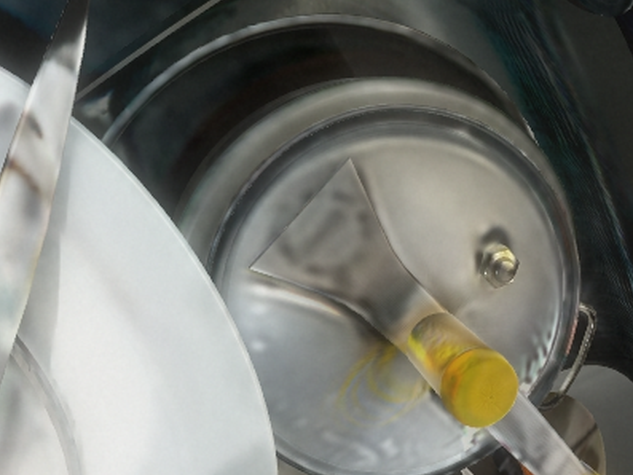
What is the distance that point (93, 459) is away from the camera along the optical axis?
0.139m

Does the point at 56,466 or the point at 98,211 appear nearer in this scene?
the point at 98,211

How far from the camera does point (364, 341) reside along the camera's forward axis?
0.204m

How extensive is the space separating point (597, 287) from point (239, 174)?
0.896 feet

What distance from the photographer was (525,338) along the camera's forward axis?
0.225 meters

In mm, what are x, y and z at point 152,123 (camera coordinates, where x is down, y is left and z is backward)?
(-45, 62, -231)

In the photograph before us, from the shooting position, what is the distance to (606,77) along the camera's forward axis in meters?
0.251

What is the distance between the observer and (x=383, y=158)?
0.658 feet

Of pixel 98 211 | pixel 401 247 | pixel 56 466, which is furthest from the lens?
pixel 401 247

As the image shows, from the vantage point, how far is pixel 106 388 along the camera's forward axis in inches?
5.08

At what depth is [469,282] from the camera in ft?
0.683

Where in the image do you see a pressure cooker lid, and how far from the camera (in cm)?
(410, 222), 20.1 cm

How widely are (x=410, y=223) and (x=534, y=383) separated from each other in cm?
9.7

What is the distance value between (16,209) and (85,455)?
71mm

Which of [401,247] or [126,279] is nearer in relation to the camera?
[126,279]

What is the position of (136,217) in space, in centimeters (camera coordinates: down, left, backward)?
(-0.4, 3.3, -11.1)

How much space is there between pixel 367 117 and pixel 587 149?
159 millimetres

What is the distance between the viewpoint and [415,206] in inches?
7.92
